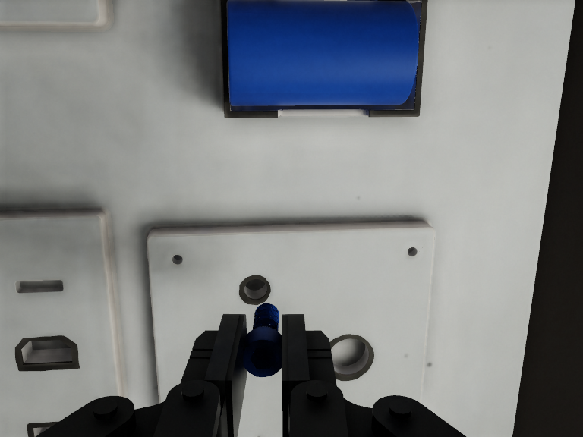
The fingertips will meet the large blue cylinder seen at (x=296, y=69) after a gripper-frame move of 10 millimetres right, 81 millimetres up and 28 millimetres forward.
